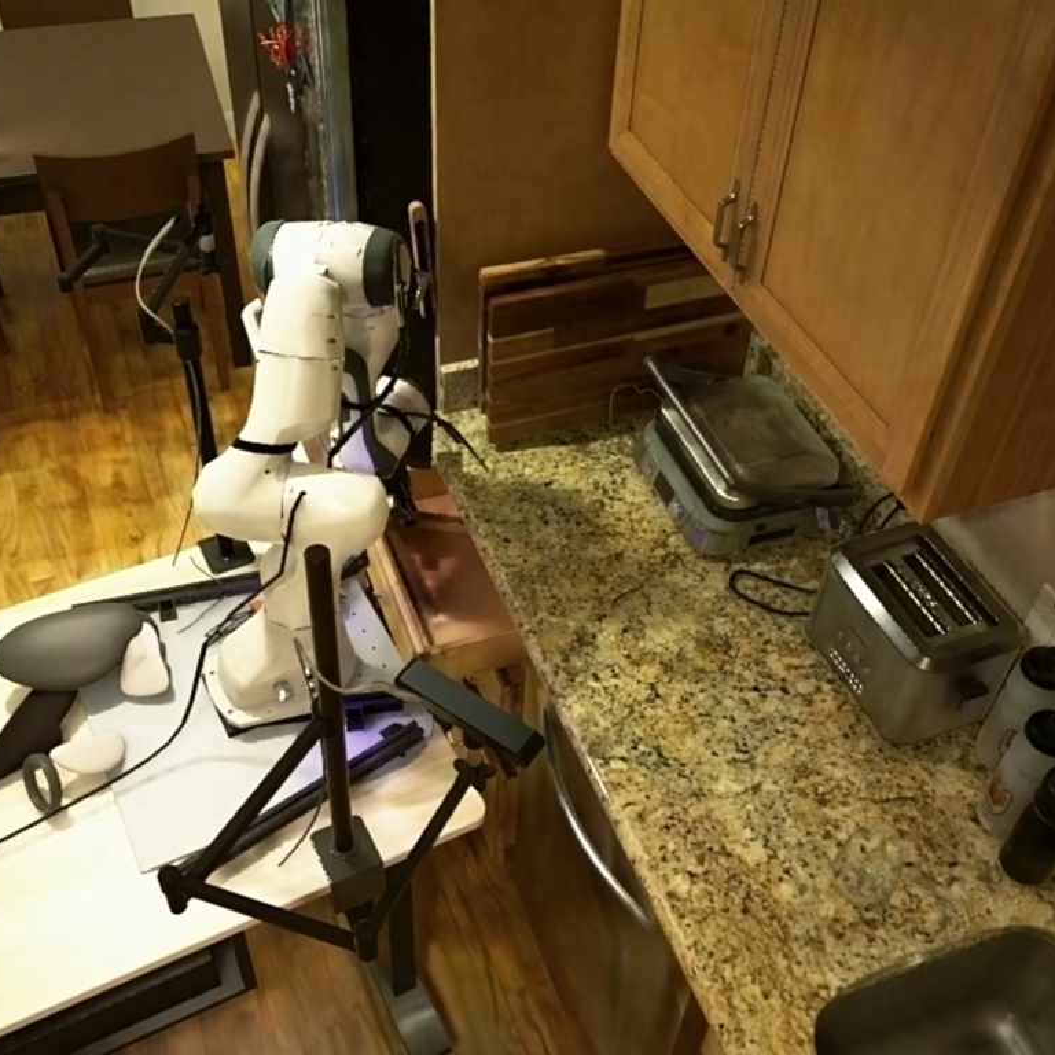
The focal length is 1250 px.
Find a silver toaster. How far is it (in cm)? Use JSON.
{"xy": [933, 680], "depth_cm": 170.5}
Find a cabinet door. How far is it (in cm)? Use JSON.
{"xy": [897, 135], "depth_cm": 134.0}
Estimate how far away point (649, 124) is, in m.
1.894
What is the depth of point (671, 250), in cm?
216.8
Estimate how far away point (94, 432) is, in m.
3.596
